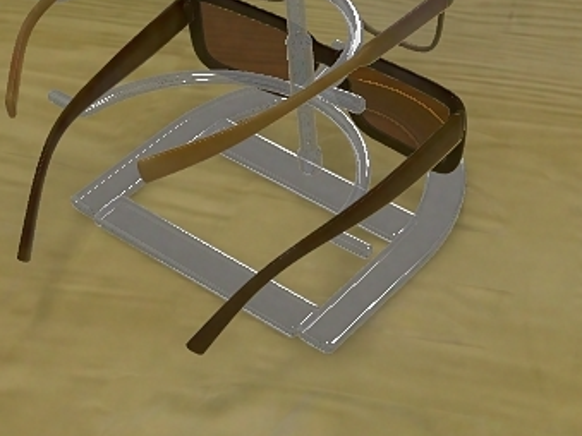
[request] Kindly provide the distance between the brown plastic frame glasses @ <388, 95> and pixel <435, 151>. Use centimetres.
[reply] 4.7 centimetres
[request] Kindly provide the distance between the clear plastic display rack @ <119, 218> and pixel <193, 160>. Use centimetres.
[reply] 15.5 centimetres
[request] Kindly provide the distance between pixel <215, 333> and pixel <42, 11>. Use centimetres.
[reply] 13.5 centimetres
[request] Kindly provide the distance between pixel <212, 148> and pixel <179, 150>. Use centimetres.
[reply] 1.1 centimetres
